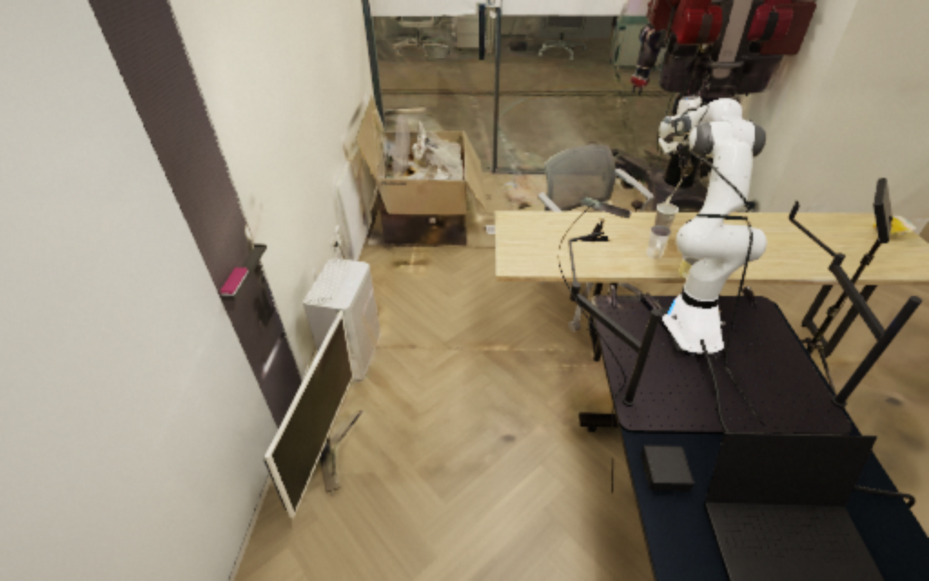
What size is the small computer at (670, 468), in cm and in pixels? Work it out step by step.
Actual span ~ 11.5 cm
Edge pixels: (644, 468), (689, 468)
Span in pixels = 689 - 644 = 45 px
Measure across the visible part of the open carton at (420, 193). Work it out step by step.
Actual span ~ 83.1 cm
Edge pixels: (420, 123), (420, 245)
Span in pixels = 245 - 123 = 122 px
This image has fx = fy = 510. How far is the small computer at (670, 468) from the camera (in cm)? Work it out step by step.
Depth = focal length * actual span / span in pixels = 510 * 11.5 / 45 = 130.3 cm
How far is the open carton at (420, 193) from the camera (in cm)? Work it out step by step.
Depth = focal length * actual span / span in pixels = 510 * 83.1 / 122 = 347.4 cm
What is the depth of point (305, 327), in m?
2.58
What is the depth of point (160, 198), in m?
1.41
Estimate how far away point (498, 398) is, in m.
2.50
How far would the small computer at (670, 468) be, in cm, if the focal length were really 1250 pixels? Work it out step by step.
Depth = focal length * actual span / span in pixels = 1250 * 11.5 / 45 = 319.4 cm
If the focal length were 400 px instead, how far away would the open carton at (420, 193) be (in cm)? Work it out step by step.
Depth = focal length * actual span / span in pixels = 400 * 83.1 / 122 = 272.5 cm
